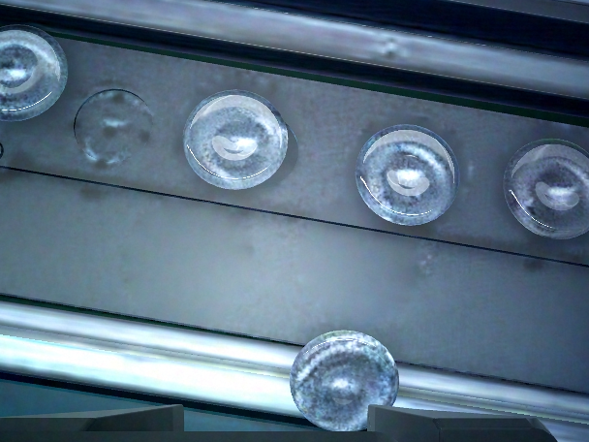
The clear lens @ 329,379 and the spot at 11,204 are 13 centimeters apart.
Relative to the camera, the clear lens @ 329,379 sits at a depth of 23 centimeters.
The segment joining the spot at 381,187 and the spot at 532,225 has a length of 6 centimeters.
Measured from the camera, the farther of the spot at 111,424 and the spot at 339,304 is the spot at 339,304.
The estimated depth of the spot at 282,232 from the camera is 25 centimeters.
From the look of it, the spot at 11,204 is 25 centimeters from the camera.
The distance between the camera and the spot at 381,187 comes out to 24 centimeters.
In camera coordinates, the spot at 207,113 has a depth of 25 centimeters.
